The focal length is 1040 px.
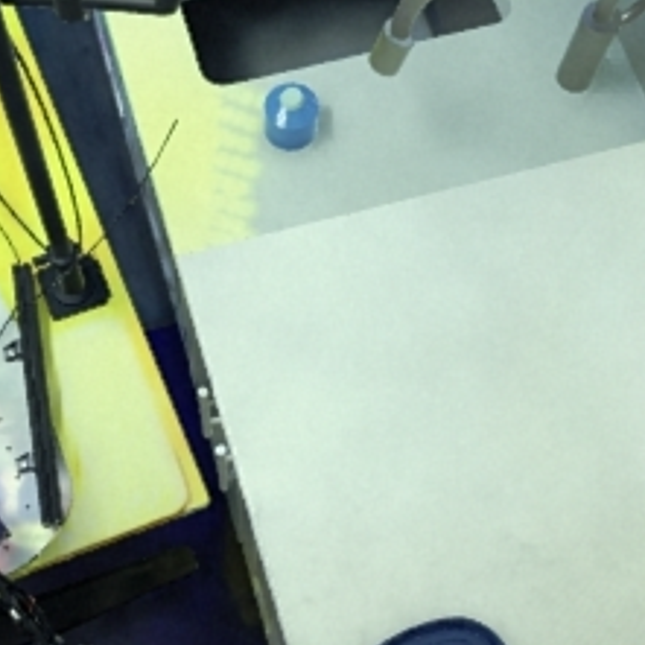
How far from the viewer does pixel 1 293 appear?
4.549 ft

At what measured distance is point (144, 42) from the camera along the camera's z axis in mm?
1396

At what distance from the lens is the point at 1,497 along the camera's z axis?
125.3 cm

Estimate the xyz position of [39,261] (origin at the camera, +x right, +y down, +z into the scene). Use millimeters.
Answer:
(-354, -75, 1294)

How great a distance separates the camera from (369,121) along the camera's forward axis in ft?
4.48

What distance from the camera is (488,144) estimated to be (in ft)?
4.46

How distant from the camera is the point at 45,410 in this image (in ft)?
4.20

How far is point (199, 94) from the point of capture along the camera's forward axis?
1.37m

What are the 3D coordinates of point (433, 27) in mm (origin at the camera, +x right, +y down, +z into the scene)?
(171, -459, 1729)

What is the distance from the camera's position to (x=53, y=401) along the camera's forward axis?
4.355 feet

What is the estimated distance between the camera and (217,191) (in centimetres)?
130.7
